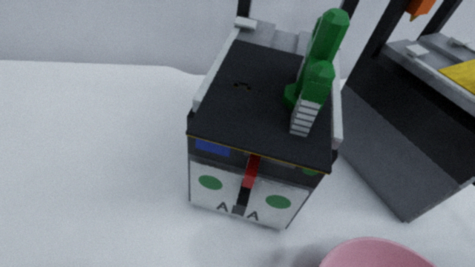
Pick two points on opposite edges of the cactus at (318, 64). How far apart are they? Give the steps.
Real size ~ 5.5 cm
Endpoints: (302, 99), (344, 11)
Size in the image = sqrt((344 - 302)**2 + (99 - 11)**2) = 98 px
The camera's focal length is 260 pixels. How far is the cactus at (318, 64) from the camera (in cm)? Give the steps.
Depth = focal length * real size / size in the image = 260 * 5.5 / 98 = 14.6 cm
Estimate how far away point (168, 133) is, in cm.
38.7
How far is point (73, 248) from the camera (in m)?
0.270
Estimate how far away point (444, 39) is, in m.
0.329
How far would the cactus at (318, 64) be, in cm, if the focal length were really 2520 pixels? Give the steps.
Depth = focal length * real size / size in the image = 2520 * 5.5 / 98 = 141.4 cm
